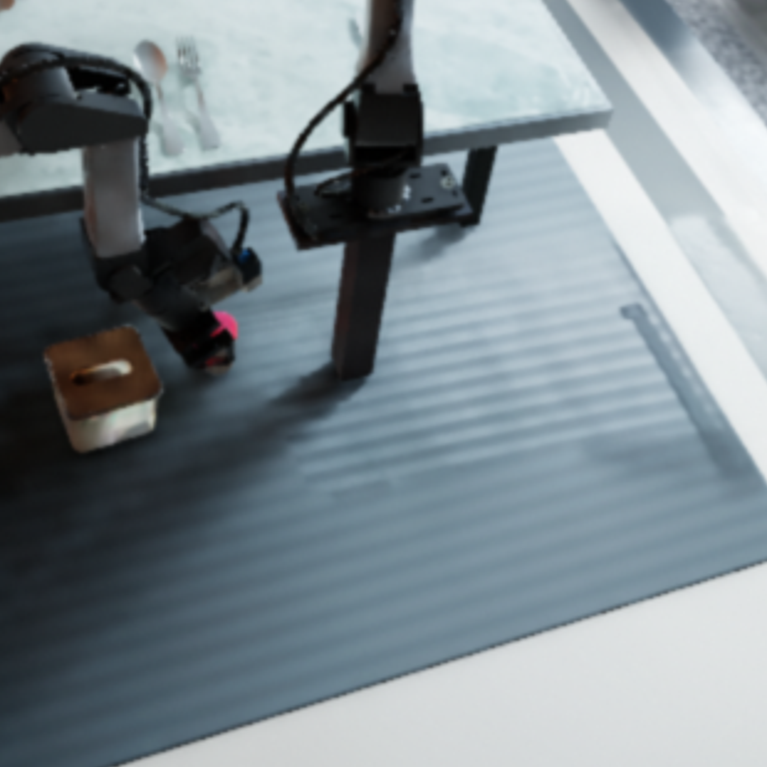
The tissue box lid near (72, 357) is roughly 0.12 m across.
